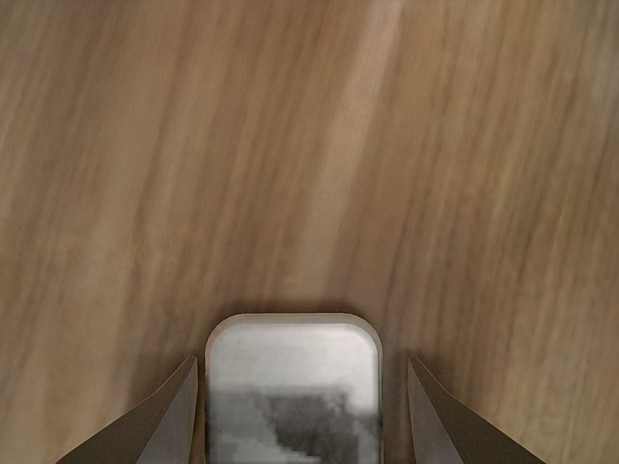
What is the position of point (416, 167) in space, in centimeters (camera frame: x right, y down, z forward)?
(3.9, -2.4, 22.4)

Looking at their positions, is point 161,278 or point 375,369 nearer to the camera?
point 375,369

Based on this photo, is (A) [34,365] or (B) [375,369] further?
(A) [34,365]

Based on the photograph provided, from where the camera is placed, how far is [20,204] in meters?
0.220

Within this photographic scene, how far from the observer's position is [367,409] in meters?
0.196

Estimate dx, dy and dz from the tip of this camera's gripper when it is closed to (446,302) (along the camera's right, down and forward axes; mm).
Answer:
(52, -24, 8)

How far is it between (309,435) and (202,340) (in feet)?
0.172

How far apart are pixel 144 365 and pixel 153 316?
0.058ft

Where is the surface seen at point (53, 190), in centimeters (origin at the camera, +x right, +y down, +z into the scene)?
(-9.3, -1.5, 22.0)

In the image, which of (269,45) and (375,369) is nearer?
(375,369)

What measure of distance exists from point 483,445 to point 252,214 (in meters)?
0.111

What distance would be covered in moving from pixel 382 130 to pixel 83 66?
113mm

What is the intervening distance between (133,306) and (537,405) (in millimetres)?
150

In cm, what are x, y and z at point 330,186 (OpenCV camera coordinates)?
(0.8, -1.7, 22.3)

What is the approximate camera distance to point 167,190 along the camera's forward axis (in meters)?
0.221

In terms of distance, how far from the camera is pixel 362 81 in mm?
226

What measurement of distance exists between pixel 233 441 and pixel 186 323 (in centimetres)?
4.7

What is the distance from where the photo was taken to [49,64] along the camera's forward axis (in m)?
0.223

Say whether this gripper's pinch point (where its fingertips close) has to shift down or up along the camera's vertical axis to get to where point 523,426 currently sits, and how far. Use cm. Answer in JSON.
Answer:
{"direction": "down", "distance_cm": 2.1}

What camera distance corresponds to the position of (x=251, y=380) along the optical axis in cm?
19.6

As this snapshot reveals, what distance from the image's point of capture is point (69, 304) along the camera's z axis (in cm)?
21.8

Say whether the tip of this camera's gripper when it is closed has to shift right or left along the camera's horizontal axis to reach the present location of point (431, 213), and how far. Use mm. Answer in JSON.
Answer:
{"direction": "right", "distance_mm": 47}

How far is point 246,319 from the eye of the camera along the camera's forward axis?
19.7 cm

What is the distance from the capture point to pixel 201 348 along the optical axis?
219 millimetres

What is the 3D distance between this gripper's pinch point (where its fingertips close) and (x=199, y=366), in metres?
0.037
